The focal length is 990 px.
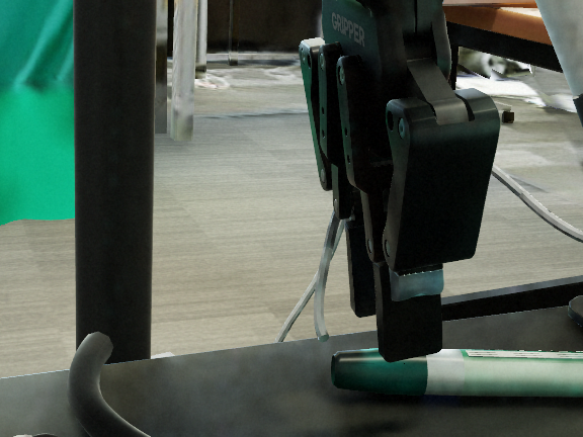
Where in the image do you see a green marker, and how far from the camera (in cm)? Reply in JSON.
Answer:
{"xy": [567, 371], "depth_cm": 37.0}

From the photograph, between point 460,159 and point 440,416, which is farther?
point 440,416

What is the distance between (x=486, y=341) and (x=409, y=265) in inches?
5.45

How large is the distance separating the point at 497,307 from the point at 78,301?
76.2 cm

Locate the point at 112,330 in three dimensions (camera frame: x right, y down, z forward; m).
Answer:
(-0.078, 0.049, 0.434)

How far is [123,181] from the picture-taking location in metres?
0.414

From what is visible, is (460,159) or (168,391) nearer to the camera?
(460,159)

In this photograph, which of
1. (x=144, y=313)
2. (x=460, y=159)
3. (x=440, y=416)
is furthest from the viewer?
(x=144, y=313)

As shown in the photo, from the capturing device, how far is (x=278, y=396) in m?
0.368

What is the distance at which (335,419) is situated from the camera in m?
0.354

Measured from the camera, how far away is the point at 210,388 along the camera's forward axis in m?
0.370

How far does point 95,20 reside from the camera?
39.3 centimetres

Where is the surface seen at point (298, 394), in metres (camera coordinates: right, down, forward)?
(0.002, 0.066, 0.371)

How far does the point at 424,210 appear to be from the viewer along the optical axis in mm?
287

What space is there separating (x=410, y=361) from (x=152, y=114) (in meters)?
0.151

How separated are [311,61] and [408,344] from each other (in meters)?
0.112

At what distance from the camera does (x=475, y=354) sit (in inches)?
14.57

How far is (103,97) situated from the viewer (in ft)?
1.318
